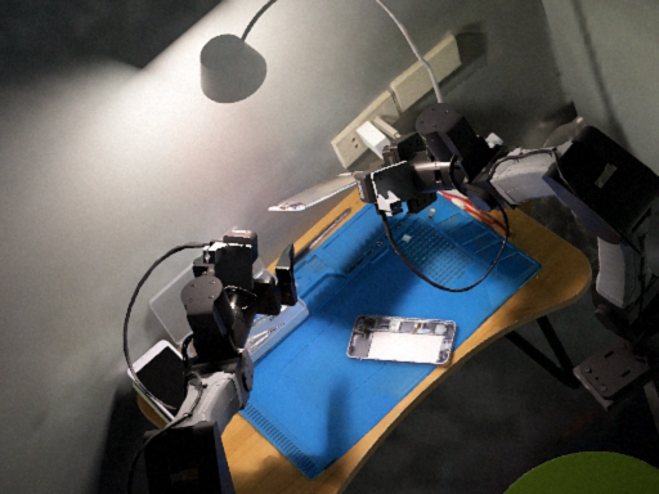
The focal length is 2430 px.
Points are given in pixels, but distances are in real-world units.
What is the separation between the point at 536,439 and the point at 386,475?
24.4 cm

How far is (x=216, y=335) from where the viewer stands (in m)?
3.146

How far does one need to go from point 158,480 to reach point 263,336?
61.7 centimetres

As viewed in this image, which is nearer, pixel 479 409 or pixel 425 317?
pixel 425 317

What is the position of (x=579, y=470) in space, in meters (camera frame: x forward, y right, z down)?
(3.419, 0.352, 0.314)

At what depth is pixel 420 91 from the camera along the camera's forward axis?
3.614m

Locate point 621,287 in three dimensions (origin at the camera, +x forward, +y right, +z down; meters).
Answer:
(3.175, 0.381, 0.053)

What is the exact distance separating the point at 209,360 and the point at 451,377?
0.827 meters

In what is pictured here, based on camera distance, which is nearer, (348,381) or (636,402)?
(348,381)

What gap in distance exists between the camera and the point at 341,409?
343.0 cm

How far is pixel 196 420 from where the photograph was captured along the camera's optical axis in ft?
9.743

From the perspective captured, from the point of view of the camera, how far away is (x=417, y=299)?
3.500 metres

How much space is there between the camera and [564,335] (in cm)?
391.7

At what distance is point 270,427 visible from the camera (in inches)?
135.56

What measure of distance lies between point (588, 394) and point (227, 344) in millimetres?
885

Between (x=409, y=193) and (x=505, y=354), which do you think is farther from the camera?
(x=505, y=354)

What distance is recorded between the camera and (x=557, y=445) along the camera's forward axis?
3.812m
